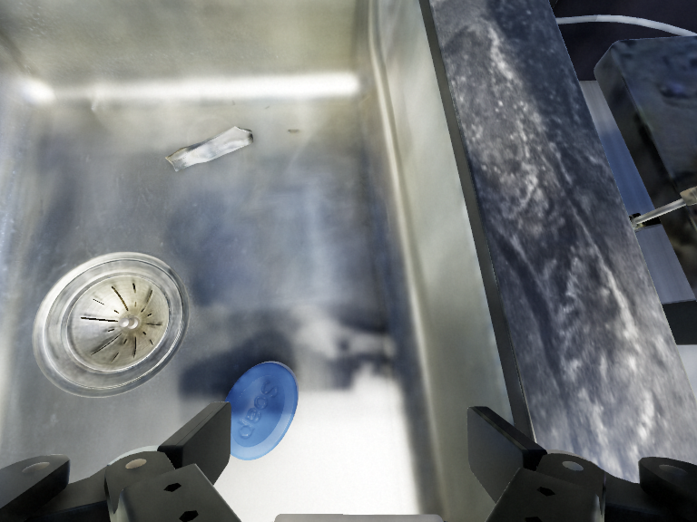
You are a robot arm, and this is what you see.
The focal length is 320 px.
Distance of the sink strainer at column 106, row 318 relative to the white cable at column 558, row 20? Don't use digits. seven hundred eighty-four millimetres
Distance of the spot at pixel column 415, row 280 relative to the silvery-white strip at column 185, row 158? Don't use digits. two hundred sixty-two millimetres
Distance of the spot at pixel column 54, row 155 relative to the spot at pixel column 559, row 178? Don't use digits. four hundred forty-six millimetres
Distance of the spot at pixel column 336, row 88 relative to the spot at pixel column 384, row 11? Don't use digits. ninety-two millimetres
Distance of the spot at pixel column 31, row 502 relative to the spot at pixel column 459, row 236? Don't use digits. two hundred three millimetres
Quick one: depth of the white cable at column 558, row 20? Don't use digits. five hundred forty-six millimetres
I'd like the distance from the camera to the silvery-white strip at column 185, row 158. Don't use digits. three hundred twenty-six millimetres
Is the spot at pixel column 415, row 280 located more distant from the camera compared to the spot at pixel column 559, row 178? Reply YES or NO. YES
